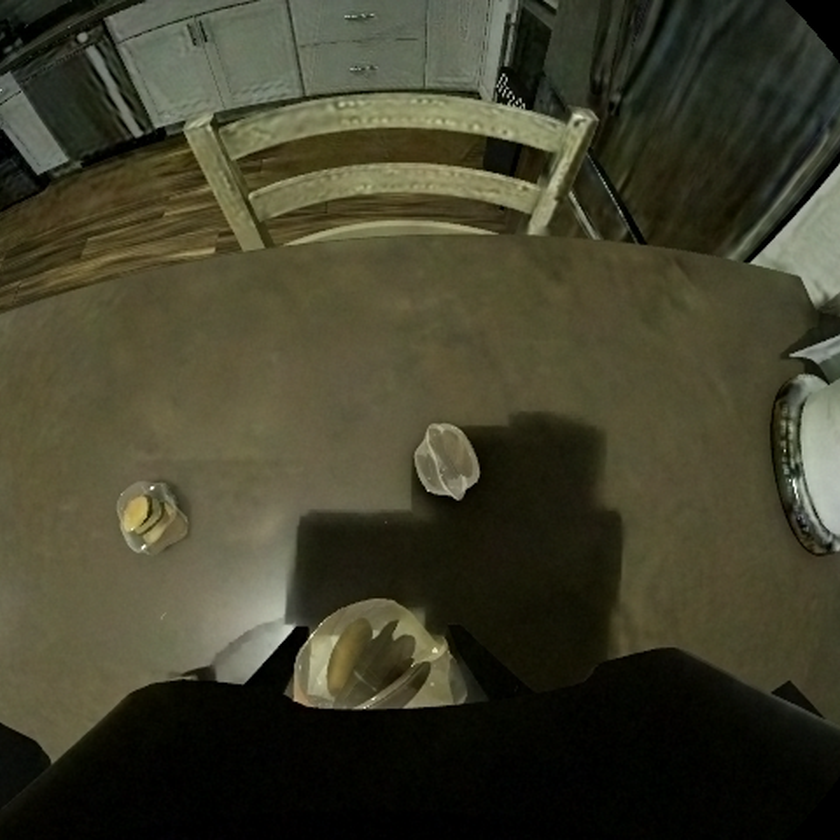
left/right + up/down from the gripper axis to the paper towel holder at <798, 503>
Right: 14.3 inches, down: 0.7 inches.
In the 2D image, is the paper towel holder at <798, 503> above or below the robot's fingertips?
Above.
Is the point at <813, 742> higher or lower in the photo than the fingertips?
Lower.
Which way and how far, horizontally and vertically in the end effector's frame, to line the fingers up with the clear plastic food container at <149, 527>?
Left: 5.3 inches, down: 0.8 inches.
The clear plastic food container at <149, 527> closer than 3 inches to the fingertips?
No.
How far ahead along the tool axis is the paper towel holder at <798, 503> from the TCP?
3.1 inches.
